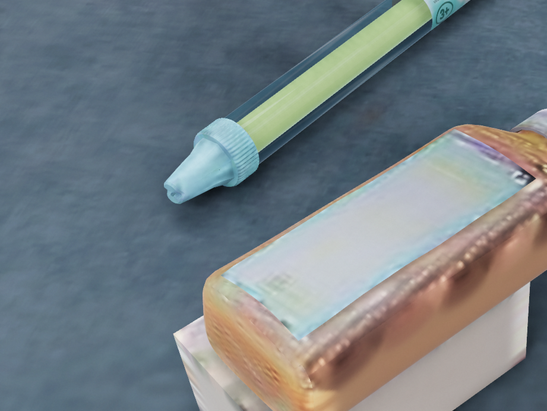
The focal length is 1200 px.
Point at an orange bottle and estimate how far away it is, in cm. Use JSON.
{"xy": [490, 239], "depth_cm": 41.4}
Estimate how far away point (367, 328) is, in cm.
38.8
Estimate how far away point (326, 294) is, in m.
0.39
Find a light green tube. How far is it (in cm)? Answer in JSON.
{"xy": [370, 47], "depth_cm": 61.3}
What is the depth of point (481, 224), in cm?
41.8
